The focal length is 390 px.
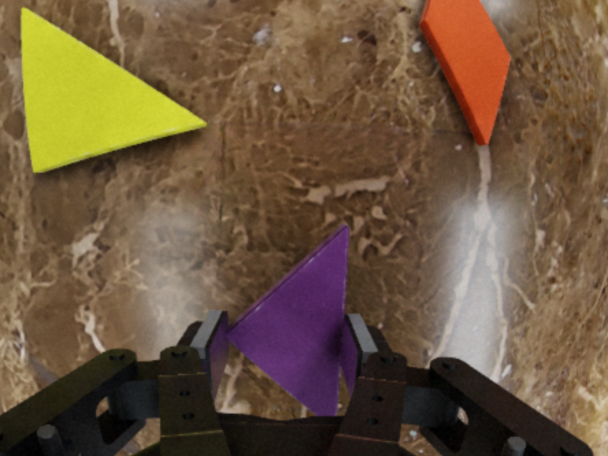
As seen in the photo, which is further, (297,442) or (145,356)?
(145,356)

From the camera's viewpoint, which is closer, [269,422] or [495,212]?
[269,422]

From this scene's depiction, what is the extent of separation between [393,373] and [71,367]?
0.187m

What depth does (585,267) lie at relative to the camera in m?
0.190

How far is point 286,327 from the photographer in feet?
0.491

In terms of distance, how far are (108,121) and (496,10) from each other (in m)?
0.203

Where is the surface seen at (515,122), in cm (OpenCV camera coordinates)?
(10.9, -5.4, 17.5)

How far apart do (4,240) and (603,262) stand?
0.355 metres

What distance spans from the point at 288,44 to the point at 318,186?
69 mm

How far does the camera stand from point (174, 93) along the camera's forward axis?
168mm

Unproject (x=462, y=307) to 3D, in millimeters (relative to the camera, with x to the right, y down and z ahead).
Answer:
(83, 42, 190)

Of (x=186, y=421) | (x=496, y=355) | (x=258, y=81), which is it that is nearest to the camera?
(x=186, y=421)

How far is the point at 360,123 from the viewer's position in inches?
6.83

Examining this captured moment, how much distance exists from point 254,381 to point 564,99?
0.229 meters

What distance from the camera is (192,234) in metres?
0.179

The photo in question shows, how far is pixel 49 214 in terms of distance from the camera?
0.175 m

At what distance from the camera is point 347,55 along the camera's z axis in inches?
6.62

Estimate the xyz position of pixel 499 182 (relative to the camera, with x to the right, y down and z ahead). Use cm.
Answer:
(9.9, -2.3, 18.0)

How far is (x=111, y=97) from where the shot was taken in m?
0.158

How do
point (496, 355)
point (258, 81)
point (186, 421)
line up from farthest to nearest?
point (496, 355), point (258, 81), point (186, 421)

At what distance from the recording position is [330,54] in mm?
168

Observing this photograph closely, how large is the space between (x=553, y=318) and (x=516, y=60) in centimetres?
14.8

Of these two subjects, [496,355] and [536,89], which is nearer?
[536,89]
